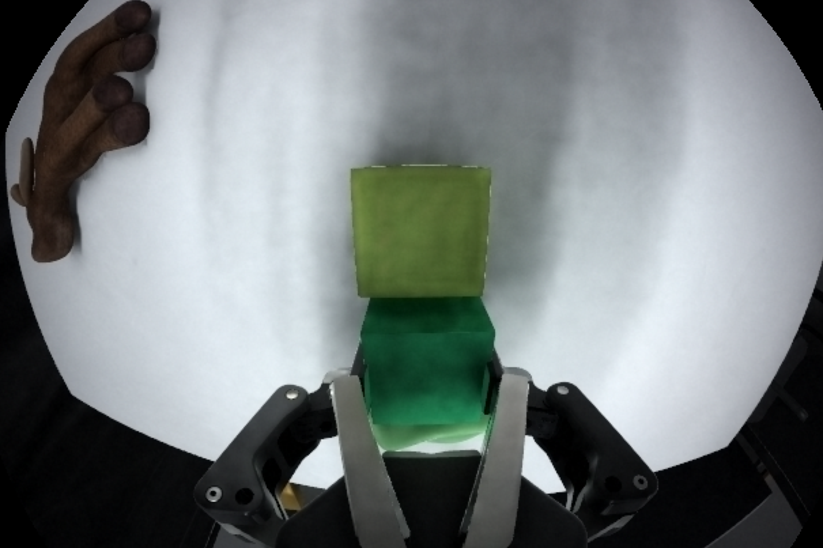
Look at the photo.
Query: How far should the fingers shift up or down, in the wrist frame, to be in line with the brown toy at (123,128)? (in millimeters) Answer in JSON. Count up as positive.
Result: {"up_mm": 143}
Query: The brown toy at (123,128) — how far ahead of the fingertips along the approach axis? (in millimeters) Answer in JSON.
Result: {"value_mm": 17}
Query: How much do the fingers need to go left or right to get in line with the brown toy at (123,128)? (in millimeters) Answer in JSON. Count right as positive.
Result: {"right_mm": -199}
